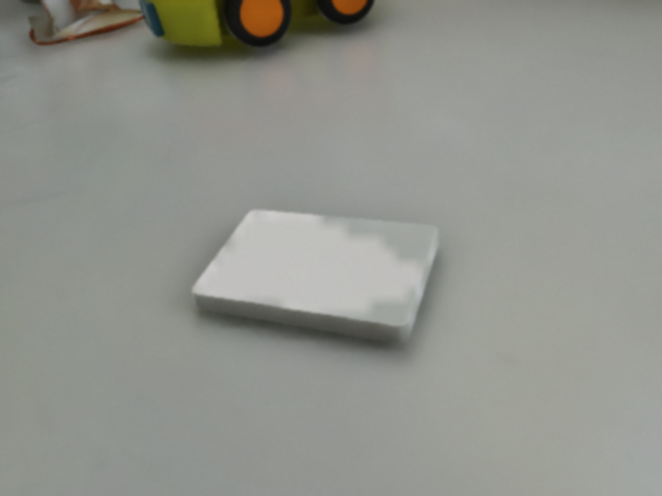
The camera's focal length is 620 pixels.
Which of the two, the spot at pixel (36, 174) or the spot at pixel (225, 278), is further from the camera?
The spot at pixel (36, 174)
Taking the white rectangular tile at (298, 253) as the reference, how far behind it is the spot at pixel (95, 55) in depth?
6.7 inches
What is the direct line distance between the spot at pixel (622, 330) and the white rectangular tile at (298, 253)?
2.7 inches
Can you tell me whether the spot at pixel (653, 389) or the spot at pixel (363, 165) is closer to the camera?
The spot at pixel (653, 389)
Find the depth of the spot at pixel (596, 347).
4.4 inches
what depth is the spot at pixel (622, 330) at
4.5 inches
